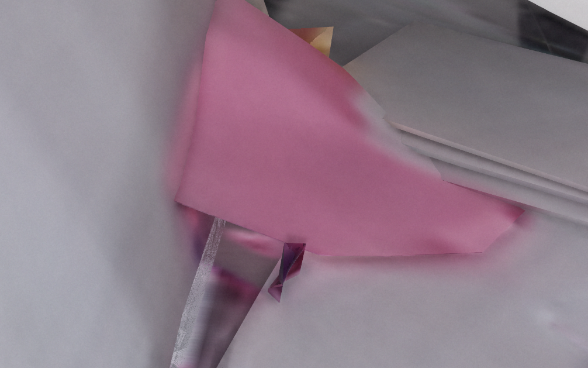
The real-world distance between the pink sheet @ (346, 176) and the dark purple scrap @ (291, 268) is approximately 0.09 metres.
From where the picture was taken, the spot at pixel (391, 131) is about 0.47 metres away.
In the real scene, the spot at pixel (391, 131) and the spot at pixel (521, 189) are separated by 0.11 metres, point to point.
Ranking the pink sheet @ (346, 176) and the dark purple scrap @ (291, 268) by depth, the farther comes out as the pink sheet.
Relative to the camera, the spot at pixel (498, 207) sits at a depth of 0.42 metres.
From the viewpoint of this photo, the spot at pixel (569, 119) is 0.48 metres away.
